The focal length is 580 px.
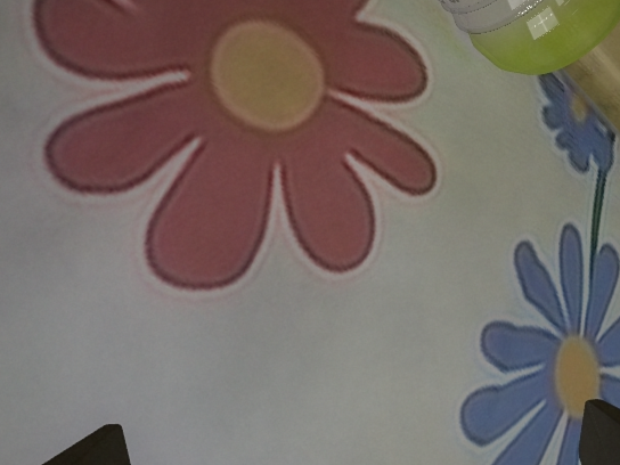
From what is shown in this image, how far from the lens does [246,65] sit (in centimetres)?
20.5

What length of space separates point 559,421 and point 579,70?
7.05 inches

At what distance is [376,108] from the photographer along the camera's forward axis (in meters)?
0.229

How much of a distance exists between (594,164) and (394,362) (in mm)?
172

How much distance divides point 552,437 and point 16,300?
0.231 m

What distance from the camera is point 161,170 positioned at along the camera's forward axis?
0.188 metres

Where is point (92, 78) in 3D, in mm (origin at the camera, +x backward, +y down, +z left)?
(-180, -47, 65)

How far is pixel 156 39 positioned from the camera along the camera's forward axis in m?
0.190

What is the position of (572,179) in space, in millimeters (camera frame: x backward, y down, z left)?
(-291, -28, -138)

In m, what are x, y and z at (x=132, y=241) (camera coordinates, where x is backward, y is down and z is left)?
(-0.182, 0.003, 0.054)

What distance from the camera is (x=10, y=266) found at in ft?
0.545

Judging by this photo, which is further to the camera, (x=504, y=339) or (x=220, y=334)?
(x=504, y=339)

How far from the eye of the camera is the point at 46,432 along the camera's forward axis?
0.166 metres

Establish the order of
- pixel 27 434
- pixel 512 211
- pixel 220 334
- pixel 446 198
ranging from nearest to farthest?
pixel 27 434 → pixel 220 334 → pixel 446 198 → pixel 512 211

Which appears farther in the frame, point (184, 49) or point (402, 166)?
point (402, 166)

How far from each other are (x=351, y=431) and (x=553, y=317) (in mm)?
124

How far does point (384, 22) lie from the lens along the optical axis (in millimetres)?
235

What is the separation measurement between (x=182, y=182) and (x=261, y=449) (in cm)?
9.2

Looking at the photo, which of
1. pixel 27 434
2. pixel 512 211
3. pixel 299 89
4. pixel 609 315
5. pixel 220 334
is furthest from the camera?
pixel 609 315

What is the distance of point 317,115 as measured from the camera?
0.216 m

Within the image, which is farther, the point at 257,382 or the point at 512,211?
the point at 512,211

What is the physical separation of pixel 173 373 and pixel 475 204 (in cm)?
14.5

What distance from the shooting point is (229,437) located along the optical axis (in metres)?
0.189
